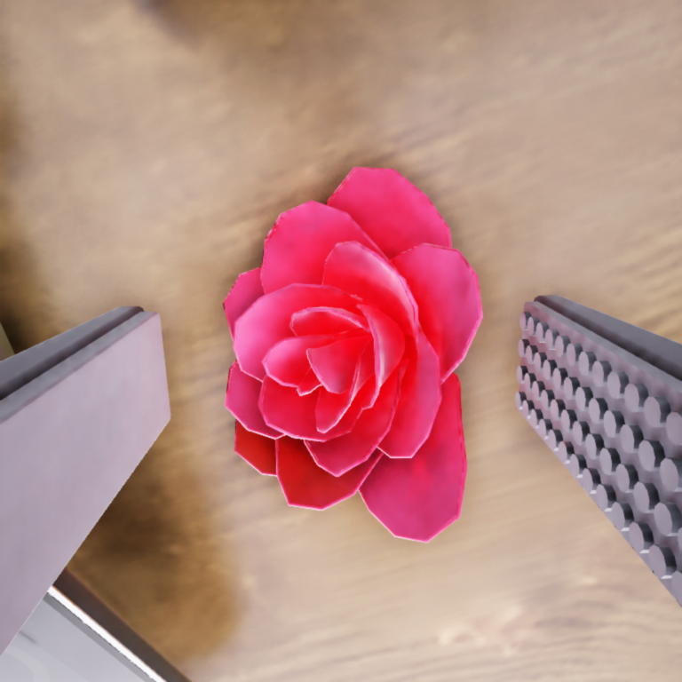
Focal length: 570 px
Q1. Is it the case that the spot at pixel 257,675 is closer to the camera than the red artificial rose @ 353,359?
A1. no

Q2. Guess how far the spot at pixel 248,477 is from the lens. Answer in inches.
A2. 5.0

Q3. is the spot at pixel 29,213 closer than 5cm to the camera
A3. no

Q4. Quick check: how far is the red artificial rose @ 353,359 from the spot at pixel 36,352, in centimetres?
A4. 4.6

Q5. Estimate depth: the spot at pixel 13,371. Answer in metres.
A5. 0.063

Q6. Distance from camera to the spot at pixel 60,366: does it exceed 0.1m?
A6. no

